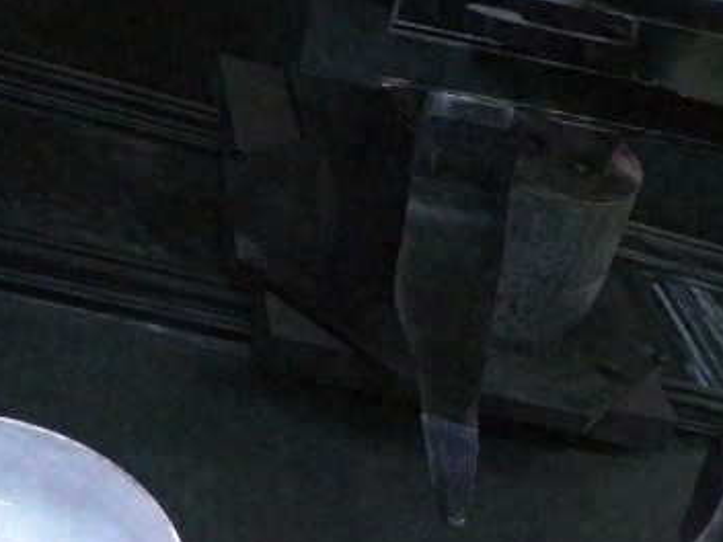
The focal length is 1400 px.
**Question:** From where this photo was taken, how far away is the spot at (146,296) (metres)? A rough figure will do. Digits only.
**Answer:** 0.56

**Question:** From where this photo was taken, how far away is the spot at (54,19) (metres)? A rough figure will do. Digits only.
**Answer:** 0.74

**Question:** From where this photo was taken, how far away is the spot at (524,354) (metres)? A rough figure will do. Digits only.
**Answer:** 0.58

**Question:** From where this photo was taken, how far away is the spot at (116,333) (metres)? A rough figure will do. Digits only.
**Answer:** 0.55

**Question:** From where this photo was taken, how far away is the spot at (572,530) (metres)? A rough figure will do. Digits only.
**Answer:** 0.54

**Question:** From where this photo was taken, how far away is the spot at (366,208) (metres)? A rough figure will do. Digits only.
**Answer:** 0.57

